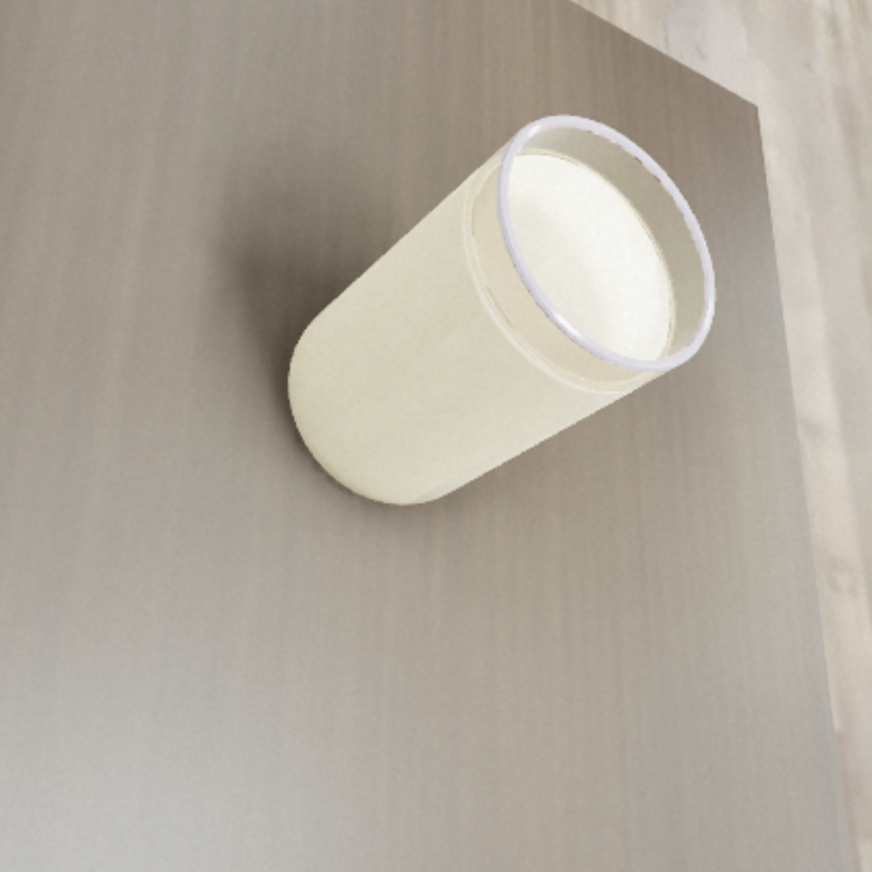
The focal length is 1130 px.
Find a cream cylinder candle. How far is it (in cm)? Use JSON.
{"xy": [580, 278], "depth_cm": 21.0}
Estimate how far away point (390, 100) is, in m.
0.299
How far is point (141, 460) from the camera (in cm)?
22.4
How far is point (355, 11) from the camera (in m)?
0.302
